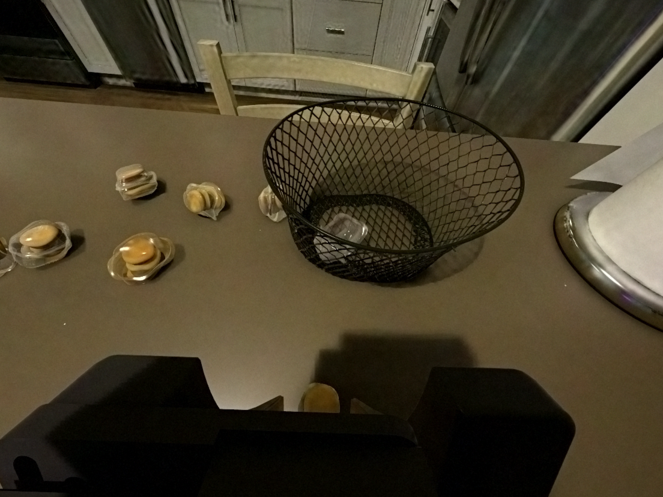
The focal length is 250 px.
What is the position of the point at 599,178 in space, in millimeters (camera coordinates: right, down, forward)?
(344, -92, 321)

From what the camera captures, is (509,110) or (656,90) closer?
(656,90)

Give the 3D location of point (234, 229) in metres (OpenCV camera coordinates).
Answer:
(-0.108, -0.022, 0.266)

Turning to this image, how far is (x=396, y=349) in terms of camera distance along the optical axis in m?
0.213

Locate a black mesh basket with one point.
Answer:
(327,200)

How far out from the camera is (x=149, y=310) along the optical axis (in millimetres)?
213

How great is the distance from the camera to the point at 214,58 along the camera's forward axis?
1.484 feet

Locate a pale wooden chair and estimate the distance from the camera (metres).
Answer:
[241,68], 0.484 metres

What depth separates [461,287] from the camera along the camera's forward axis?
25.0 centimetres

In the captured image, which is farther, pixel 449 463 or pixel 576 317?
pixel 576 317

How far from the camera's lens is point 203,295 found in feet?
0.736

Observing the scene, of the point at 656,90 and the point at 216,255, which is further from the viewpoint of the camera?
the point at 656,90

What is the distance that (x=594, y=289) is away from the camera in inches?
10.24

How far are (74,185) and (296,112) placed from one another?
29.1 centimetres

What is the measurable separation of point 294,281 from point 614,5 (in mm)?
657

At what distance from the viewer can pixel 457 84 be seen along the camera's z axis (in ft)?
2.704

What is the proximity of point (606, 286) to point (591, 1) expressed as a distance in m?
0.522

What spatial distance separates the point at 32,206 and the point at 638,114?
2.805 ft

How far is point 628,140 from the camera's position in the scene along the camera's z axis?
410mm
